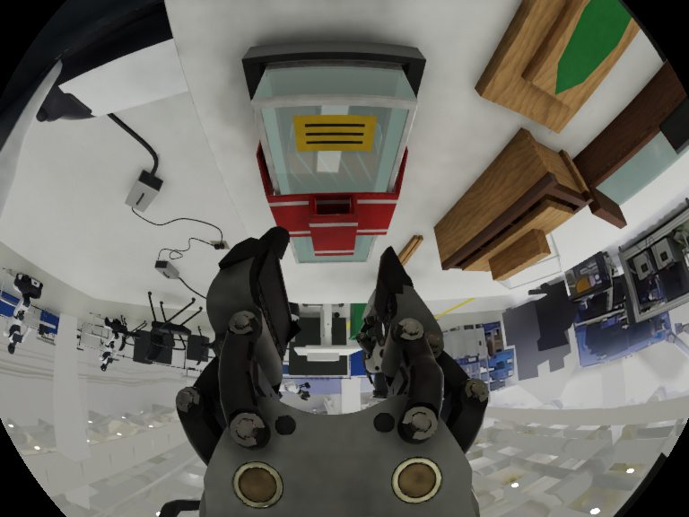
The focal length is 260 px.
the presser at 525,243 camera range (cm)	15.9
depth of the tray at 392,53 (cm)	8.5
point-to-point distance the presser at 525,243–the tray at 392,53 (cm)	15.4
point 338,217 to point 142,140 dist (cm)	118.2
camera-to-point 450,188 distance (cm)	19.7
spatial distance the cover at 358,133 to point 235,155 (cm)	10.4
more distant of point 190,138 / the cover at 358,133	point 190,138
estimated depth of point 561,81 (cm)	7.9
